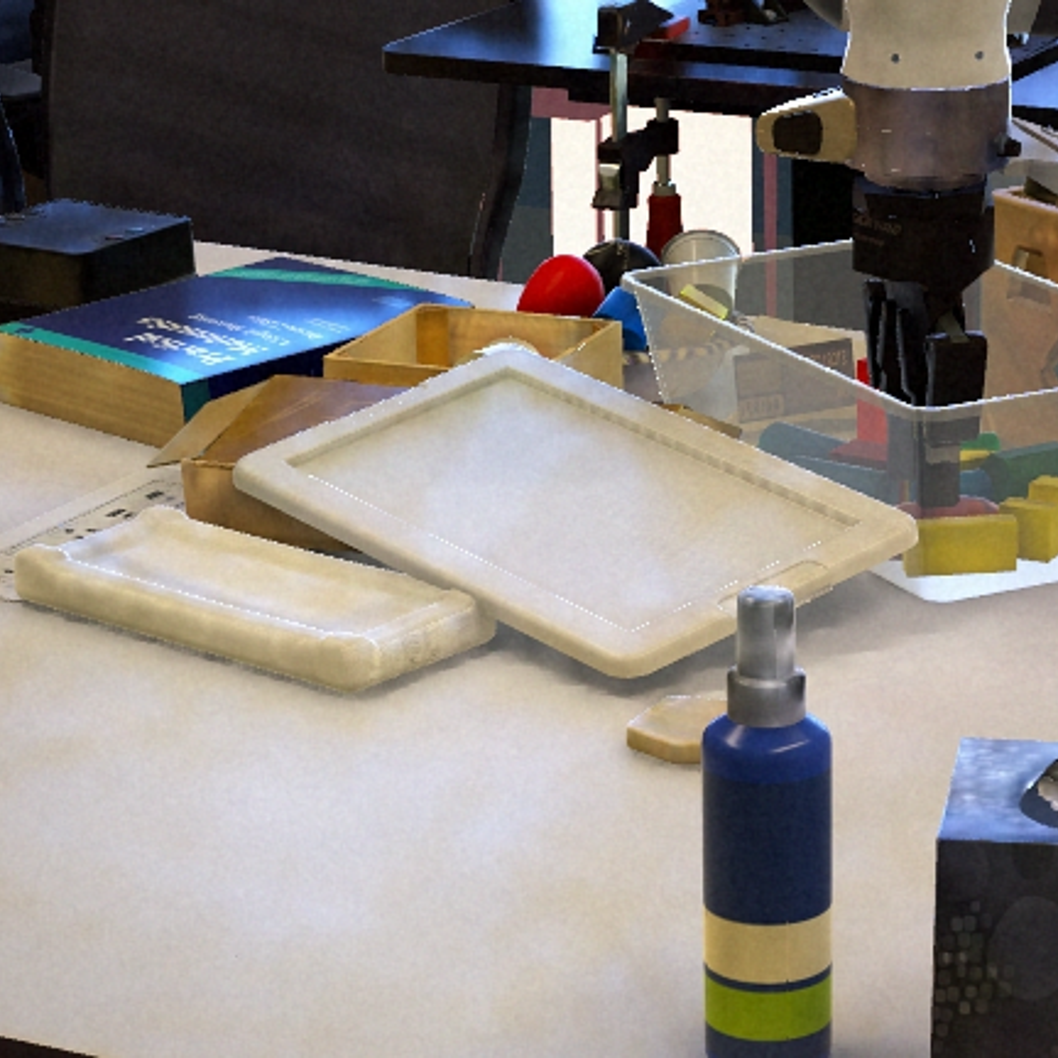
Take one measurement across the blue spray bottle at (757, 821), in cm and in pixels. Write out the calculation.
True span ≈ 4.9 cm
Edge pixels: (703, 821), (832, 821)
Apparent span = 832 - 703 = 129 px
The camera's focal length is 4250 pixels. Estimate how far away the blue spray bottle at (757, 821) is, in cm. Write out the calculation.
Distance from the camera = focal length · true span / apparent span = 4250 · 4.9 / 129 = 161.4 cm
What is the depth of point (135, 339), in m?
2.558
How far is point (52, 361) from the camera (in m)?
2.554
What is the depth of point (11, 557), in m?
2.304
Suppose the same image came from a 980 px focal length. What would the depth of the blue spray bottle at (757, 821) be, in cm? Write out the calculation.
Distance from the camera = focal length · true span / apparent span = 980 · 4.9 / 129 = 37.2 cm
